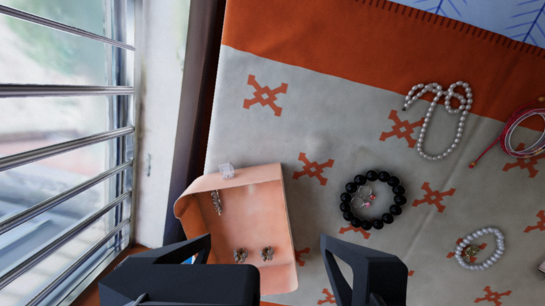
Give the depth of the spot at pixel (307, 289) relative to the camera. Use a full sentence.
The distance between the lens and the spot at pixel (307, 289) is 12.9 inches.
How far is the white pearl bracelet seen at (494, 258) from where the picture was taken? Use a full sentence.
The white pearl bracelet seen at (494, 258) sits 11.6 inches from the camera.
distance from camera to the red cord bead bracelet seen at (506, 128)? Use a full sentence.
The camera sees the red cord bead bracelet seen at (506, 128) at a depth of 9.1 inches.
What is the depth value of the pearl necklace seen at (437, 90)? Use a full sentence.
Along the camera's viewing axis, the pearl necklace seen at (437, 90) is 8.6 inches out.
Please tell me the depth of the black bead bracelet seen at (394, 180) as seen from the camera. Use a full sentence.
The distance from the camera to the black bead bracelet seen at (394, 180) comes out to 9.6 inches.
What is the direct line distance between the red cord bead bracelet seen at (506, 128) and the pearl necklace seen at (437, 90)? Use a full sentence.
Between the red cord bead bracelet seen at (506, 128) and the pearl necklace seen at (437, 90), the distance is 4.1 inches.
